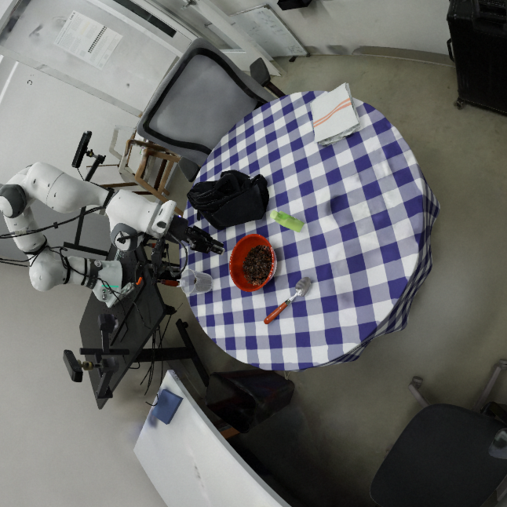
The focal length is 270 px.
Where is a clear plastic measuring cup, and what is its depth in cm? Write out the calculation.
Position in the image: (206, 283)
Edge pixels: (179, 281), (212, 281)
Size in pixels = 212 - 179 = 33 px
Real size ≈ 11.4 cm
Distance = focal length * real size / size in pixels = 270 * 11.4 / 33 = 93.3 cm
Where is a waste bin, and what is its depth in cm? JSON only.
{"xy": [238, 408], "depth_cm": 124.4}
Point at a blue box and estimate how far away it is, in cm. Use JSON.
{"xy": [173, 401], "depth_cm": 86.6}
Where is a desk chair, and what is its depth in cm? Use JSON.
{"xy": [431, 447], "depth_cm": 50.7}
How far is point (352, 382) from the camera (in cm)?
115.8
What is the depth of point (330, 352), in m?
0.588
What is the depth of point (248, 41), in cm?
167.6
